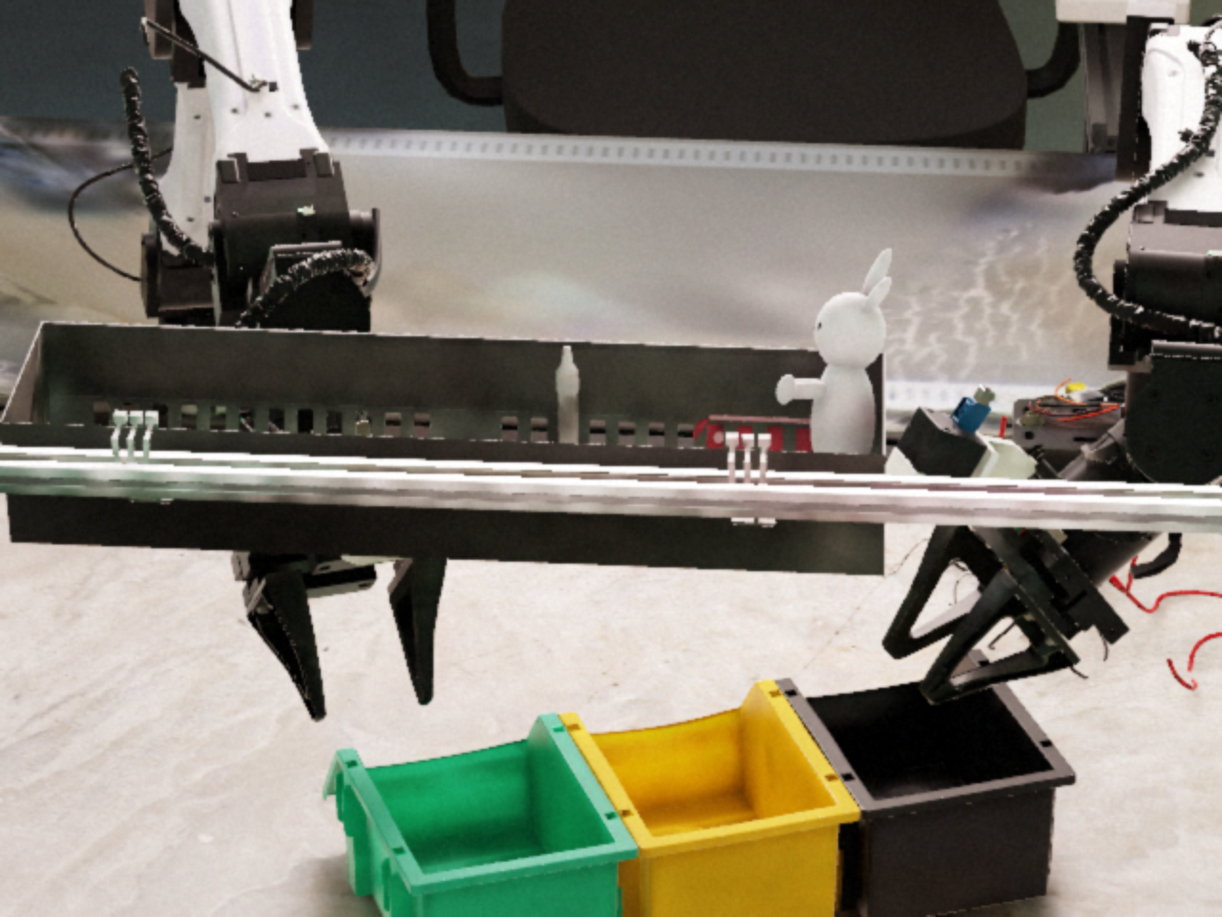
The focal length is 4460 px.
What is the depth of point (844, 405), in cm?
204.9
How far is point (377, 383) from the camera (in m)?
2.10
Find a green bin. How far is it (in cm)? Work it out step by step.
Position in the image: (478, 849)
Edges: (336, 814), (618, 814)
Size in the image = 618 - 336 = 282 px
Actual size ≈ 15.3 cm
Depth = focal length · actual size / size in the image = 4460 · 15.3 / 282 = 242.0 cm
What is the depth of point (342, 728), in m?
2.51
